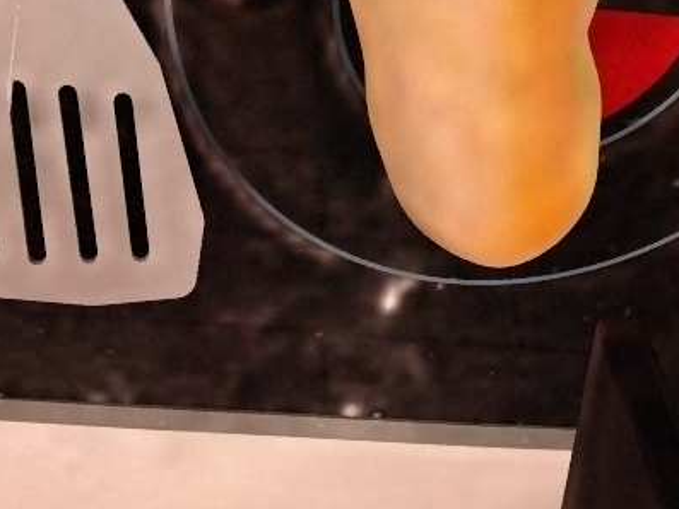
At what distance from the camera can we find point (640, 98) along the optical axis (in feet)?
0.62

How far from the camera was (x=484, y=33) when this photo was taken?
0.493 feet

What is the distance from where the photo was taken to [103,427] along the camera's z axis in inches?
8.77

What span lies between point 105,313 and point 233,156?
3.7 centimetres

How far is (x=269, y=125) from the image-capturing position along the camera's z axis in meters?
0.18

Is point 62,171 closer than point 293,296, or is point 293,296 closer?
point 62,171

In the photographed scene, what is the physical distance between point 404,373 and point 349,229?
0.03 metres

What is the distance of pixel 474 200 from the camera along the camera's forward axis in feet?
0.54

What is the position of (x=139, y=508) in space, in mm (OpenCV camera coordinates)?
(-39, 50, 236)

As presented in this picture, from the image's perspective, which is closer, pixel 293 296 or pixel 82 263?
pixel 82 263

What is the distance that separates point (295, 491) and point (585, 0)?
0.400 ft

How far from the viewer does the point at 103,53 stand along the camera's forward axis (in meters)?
0.17

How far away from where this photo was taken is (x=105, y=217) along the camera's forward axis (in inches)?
6.93

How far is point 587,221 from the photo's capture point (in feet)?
0.66

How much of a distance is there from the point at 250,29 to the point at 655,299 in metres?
0.09

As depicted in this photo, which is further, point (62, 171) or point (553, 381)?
point (553, 381)

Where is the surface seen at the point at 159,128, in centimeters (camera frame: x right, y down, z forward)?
(-2.6, -1.8, 17.3)
